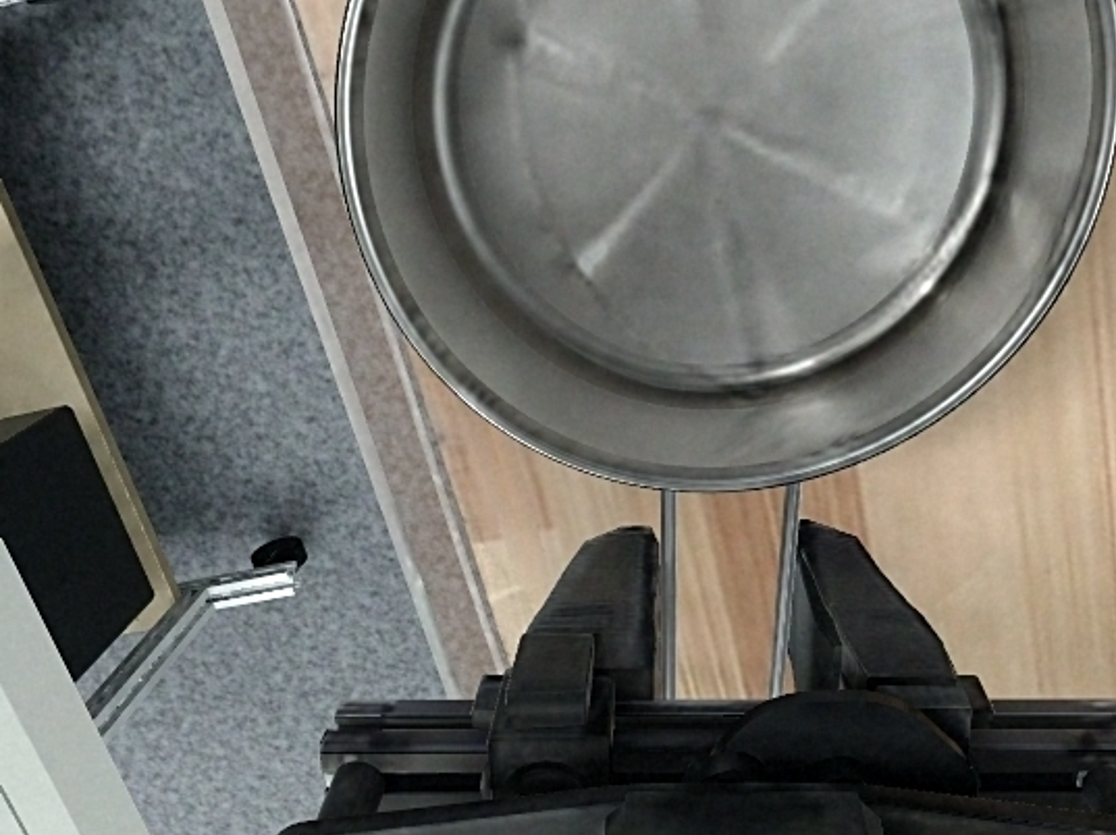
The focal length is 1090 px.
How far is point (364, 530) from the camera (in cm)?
89.5
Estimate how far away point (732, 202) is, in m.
0.17
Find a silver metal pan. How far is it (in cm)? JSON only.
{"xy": [605, 69], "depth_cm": 16.1}
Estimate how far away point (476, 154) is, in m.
0.17
